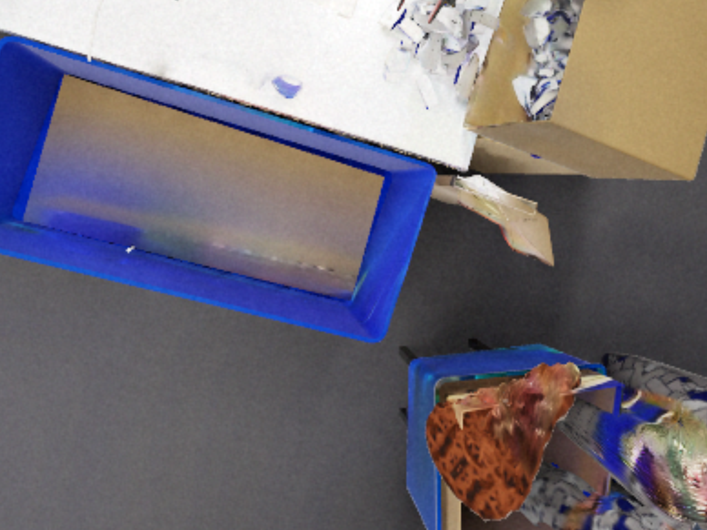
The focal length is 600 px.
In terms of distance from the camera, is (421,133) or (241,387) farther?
(241,387)

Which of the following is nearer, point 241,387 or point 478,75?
point 478,75

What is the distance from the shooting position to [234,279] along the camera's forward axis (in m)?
1.768

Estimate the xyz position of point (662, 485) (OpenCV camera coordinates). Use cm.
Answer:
(78.2, 55.6, 147.9)

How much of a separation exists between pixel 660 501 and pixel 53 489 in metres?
1.877

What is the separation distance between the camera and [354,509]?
2414 millimetres

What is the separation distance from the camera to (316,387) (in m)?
2.314

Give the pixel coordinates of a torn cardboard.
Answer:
(529, 241)

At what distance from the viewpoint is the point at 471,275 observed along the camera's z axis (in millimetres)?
2364

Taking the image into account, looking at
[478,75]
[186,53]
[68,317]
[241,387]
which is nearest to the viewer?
[186,53]

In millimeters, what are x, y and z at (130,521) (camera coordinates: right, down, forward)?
(-733, 858, 2264)

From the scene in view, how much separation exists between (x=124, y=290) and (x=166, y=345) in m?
0.230

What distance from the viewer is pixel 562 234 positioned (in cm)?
241.3

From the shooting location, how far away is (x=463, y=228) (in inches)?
91.70

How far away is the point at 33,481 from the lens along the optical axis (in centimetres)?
218.6

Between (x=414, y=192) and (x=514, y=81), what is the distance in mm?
398

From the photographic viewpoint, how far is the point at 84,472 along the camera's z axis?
87.05 inches

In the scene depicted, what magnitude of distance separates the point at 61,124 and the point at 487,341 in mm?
1643
